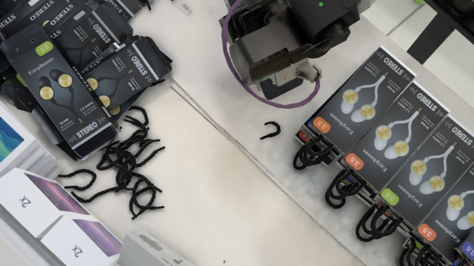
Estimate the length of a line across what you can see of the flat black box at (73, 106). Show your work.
True span ≈ 22.3 cm
Edge pixels: (19, 31), (103, 147)
Span in pixels = √((103 − 19)² + (147 − 31)²) = 143 px
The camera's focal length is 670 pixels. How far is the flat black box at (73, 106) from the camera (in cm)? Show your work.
Depth = focal length × true span / span in pixels = 670 × 22.3 / 143 = 104.5 cm
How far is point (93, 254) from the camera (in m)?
0.865
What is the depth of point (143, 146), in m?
1.069
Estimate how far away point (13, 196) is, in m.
0.878
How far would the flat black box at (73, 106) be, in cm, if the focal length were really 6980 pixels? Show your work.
Depth = focal length × true span / span in pixels = 6980 × 22.3 / 143 = 1088.5 cm
